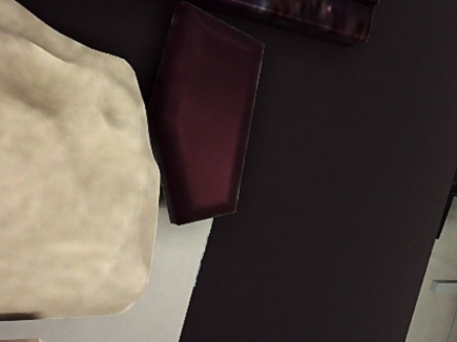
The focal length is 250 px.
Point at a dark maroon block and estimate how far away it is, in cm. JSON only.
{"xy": [205, 72], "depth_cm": 10.9}
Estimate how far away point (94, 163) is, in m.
0.07
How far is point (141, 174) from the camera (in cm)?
7.0
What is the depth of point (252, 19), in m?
0.14
